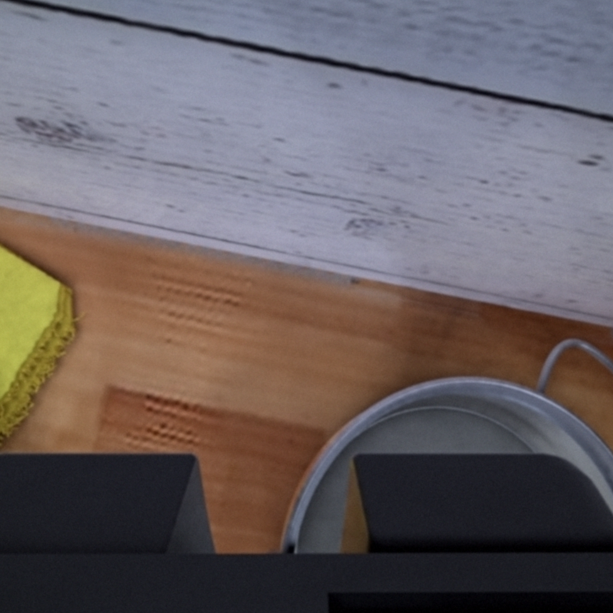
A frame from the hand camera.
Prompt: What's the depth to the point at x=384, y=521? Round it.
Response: It's about 0.04 meters away.

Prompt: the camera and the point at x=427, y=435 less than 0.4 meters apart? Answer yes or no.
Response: Yes

